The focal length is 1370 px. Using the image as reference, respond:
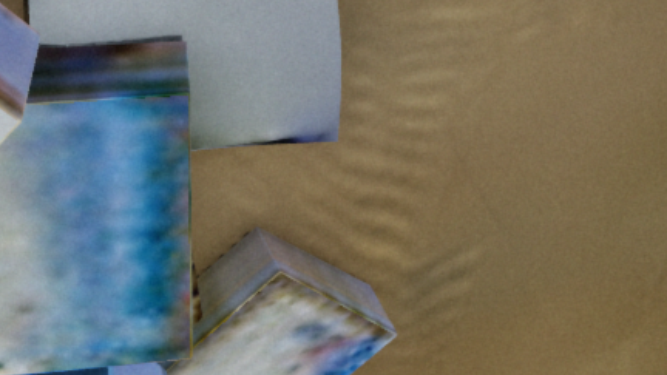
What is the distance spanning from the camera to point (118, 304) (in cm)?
41.6

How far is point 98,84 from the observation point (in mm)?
372

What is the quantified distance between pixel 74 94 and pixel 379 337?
201 mm

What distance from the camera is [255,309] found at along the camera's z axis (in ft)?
1.61

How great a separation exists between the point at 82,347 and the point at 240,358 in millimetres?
99

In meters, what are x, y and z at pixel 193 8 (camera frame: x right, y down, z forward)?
(-0.040, -0.051, 0.388)

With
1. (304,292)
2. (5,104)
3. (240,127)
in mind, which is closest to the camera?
(5,104)

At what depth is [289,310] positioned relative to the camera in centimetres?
49.8

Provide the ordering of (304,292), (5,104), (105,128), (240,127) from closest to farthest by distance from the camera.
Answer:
(5,104)
(105,128)
(240,127)
(304,292)

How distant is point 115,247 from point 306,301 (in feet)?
0.37

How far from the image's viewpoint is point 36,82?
1.215 feet

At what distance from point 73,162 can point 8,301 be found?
0.182ft

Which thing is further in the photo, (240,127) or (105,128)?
(240,127)

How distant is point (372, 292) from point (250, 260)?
0.07 meters

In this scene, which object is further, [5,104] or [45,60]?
[45,60]

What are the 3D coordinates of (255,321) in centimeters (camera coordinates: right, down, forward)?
(-2.8, 4.9, 49.7)

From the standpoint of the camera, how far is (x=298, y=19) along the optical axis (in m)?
0.40

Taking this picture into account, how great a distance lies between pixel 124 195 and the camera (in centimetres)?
39.0

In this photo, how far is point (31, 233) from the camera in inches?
15.46

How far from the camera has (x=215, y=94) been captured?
0.41 metres

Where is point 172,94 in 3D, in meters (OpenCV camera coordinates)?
(-0.044, -0.025, 0.371)

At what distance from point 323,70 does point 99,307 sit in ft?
0.33

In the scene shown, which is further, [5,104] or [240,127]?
[240,127]
